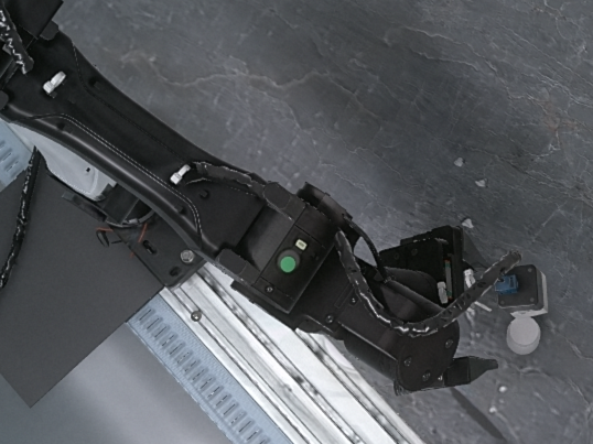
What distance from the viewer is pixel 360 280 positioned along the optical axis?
853 millimetres

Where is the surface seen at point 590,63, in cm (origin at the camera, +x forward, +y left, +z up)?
(120.9, -28.0, 15.1)

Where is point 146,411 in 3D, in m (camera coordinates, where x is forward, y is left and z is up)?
(1.186, 0.140, -0.176)

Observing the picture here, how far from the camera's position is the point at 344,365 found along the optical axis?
3.853 feet

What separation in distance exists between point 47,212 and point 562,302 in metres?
0.498

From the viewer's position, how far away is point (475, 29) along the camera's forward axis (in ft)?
4.048

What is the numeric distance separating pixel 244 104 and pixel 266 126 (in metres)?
0.032

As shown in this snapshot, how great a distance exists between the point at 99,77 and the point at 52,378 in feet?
1.527

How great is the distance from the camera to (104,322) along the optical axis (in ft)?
3.973

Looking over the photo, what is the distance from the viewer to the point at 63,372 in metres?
1.205

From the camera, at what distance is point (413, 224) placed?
1.198m

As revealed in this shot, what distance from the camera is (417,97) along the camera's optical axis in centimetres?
122.7

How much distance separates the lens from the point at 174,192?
0.836 metres

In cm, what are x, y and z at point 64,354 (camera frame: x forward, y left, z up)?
(120.9, 21.8, -12.5)

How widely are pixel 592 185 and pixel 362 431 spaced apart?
314 mm

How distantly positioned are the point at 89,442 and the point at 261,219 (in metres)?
0.414

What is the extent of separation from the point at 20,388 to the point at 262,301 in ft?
1.397

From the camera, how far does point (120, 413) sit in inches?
46.83
